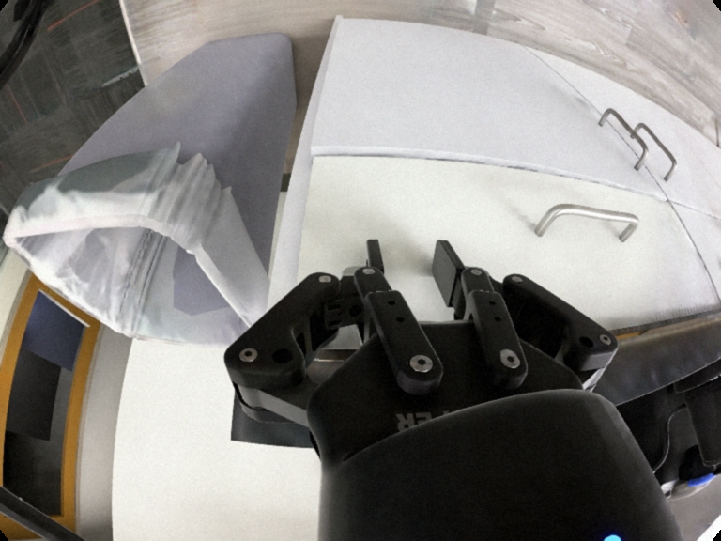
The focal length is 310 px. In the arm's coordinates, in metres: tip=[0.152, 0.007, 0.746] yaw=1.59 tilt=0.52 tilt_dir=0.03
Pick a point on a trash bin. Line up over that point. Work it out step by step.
Trash bin: pixel (189, 234)
Going straight down, the gripper lands at: (367, 7)
Error right in the picture ≈ -0.176 m
Error up in the picture ≈ -0.052 m
Picture right, in the arm's axes = (cos(yaw), sin(yaw)) = (cos(1.59), sin(1.59)) = (-0.019, 1.000)
Picture up, in the arm's axes = (-sin(yaw), cos(yaw)) = (-1.000, -0.019)
Move = error right * picture right + error up * picture up = -0.176 * (-0.019, 1.000) + (-0.052) * (-1.000, -0.019) = (0.055, -0.175) m
New position = tip + move = (0.152, 0.007) + (0.055, -0.175) = (0.207, -0.168) m
Length of the move = sqrt(0.055^2 + (-0.175)^2) = 0.183 m
Lined up to begin with (within 0.02 m)? 0.183 >= 0.02, so no
